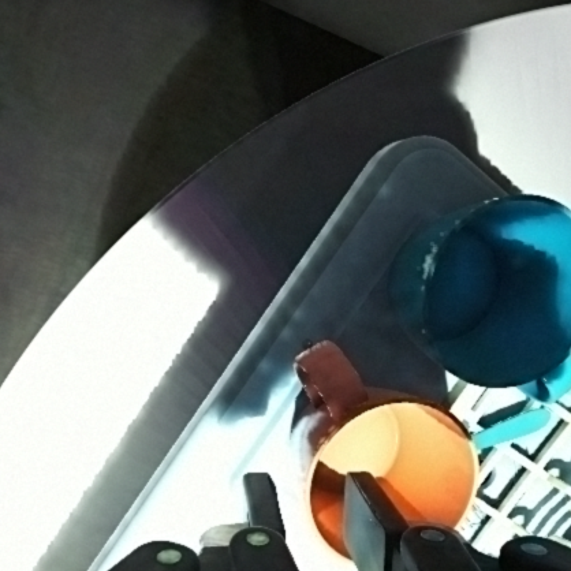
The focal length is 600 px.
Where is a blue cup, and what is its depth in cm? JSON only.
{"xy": [477, 305], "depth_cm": 22.0}
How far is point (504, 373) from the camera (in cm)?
19.3
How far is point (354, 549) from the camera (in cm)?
16.0
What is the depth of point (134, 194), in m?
1.287
